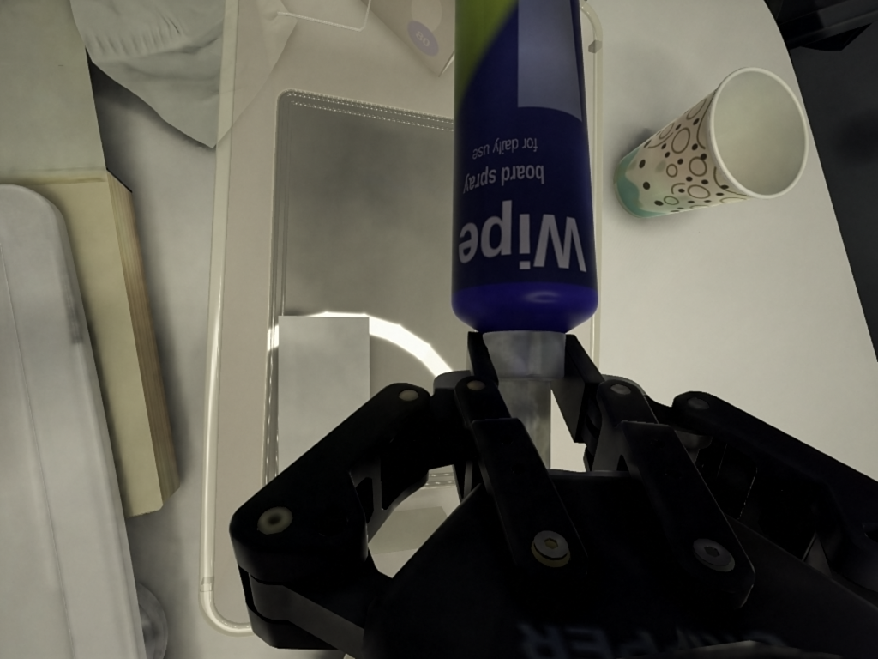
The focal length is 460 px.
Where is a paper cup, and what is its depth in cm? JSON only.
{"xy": [760, 129], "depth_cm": 34.4}
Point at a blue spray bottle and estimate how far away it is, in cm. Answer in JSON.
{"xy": [512, 150], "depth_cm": 14.9}
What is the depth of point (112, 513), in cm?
23.7
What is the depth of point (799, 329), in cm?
47.3
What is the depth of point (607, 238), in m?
0.405
